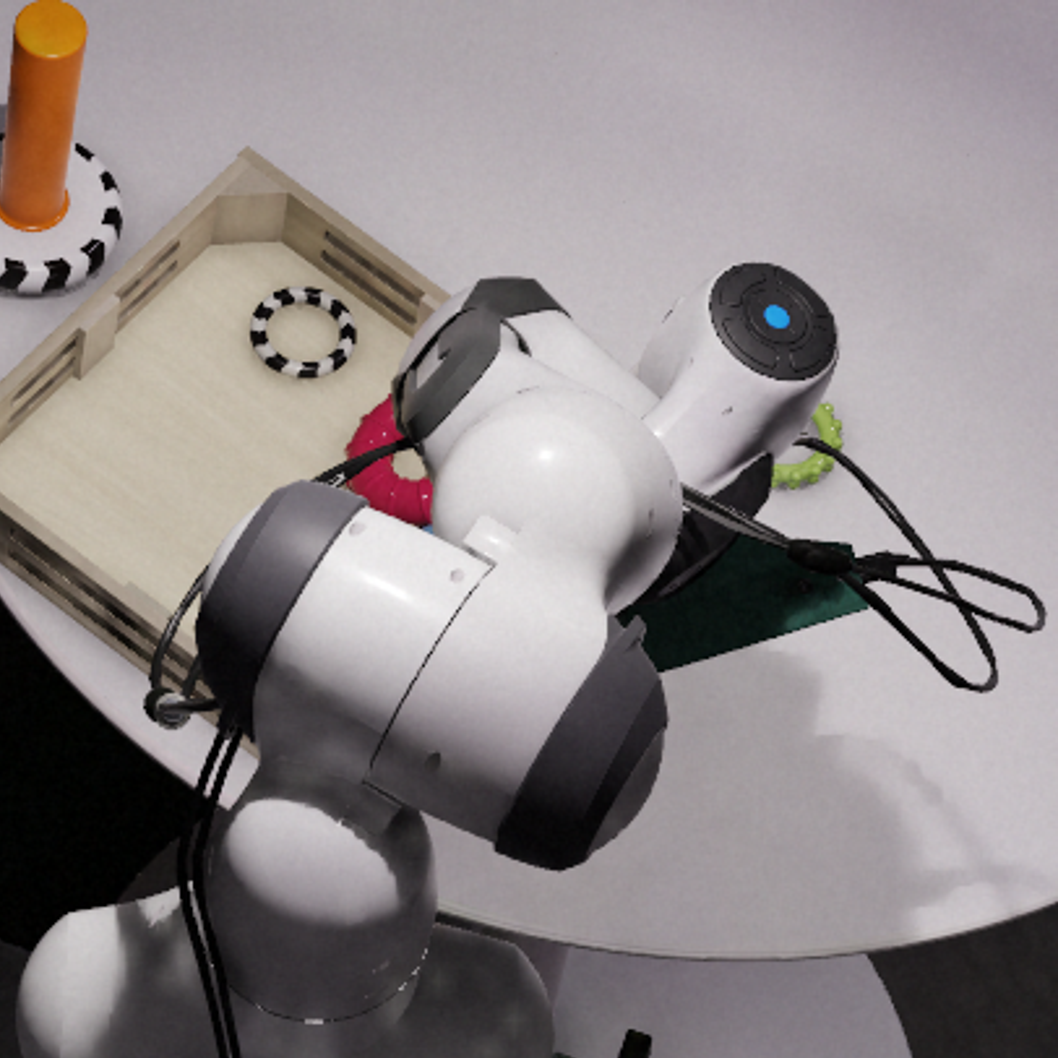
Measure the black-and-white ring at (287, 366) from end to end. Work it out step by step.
Real size ≈ 6.0 cm
Edges: (250, 333), (357, 333)
Apparent size = 357 − 250 = 107 px
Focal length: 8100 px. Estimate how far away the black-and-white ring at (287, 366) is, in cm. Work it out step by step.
Depth = focal length × real size / apparent size = 8100 × 6.0 / 107 = 454.2 cm
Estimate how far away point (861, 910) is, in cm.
439.1
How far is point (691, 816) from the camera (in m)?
4.415
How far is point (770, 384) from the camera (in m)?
3.936
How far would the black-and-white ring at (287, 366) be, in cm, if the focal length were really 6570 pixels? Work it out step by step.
Depth = focal length × real size / apparent size = 6570 × 6.0 / 107 = 368.4 cm
